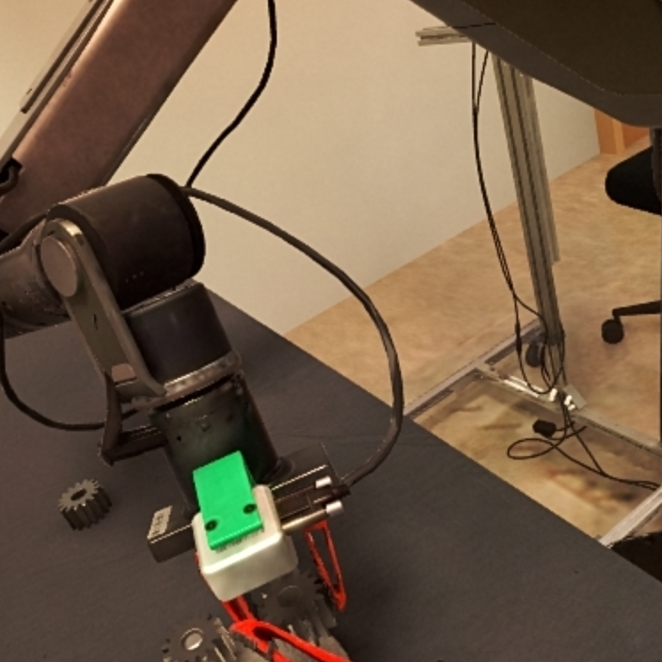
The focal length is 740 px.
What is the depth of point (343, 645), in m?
0.48
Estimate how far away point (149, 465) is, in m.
0.73
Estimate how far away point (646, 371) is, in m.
2.02
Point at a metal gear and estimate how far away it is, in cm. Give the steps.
Pixel: (82, 506)
Endpoints: (74, 488), (97, 525)
Span in the image = sqrt((97 - 74)**2 + (525 - 488)**2) = 44 px
Real span ~ 4.3 cm
Distance from the camera = focal length * real span / span in the image = 740 * 4.3 / 44 = 72.3 cm
